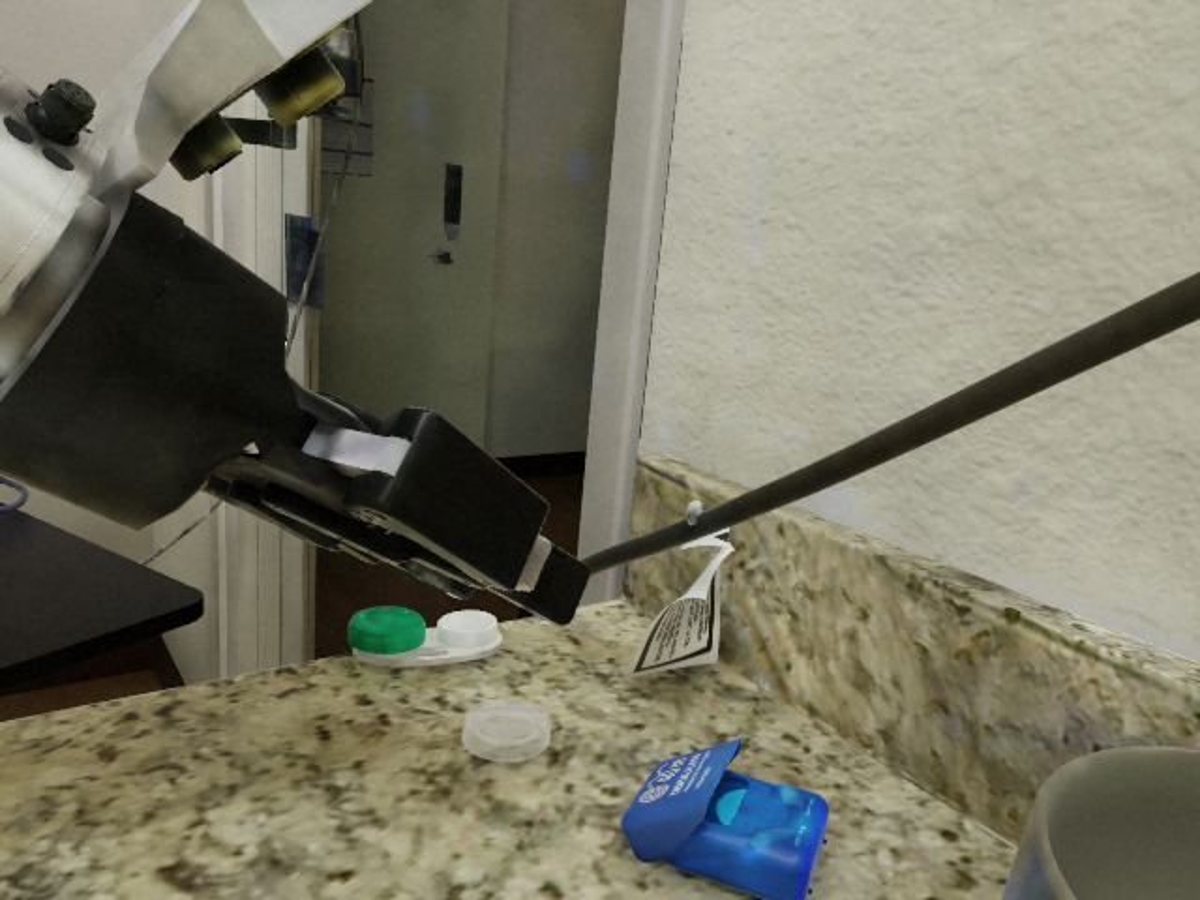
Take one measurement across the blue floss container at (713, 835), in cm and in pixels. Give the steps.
Real size ≈ 5.7 cm
Opposite edges: (643, 785), (826, 842)
Size in the image = √((826 - 643)² + (842 - 785)²) = 192 px
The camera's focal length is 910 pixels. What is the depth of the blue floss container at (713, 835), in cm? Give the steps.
Depth = focal length · real size / size in the image = 910 · 5.7 / 192 = 27.0 cm
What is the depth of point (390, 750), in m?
0.320
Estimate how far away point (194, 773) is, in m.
0.298
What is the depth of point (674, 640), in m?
0.374
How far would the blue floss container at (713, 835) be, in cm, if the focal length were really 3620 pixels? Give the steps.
Depth = focal length · real size / size in the image = 3620 · 5.7 / 192 = 107.5 cm
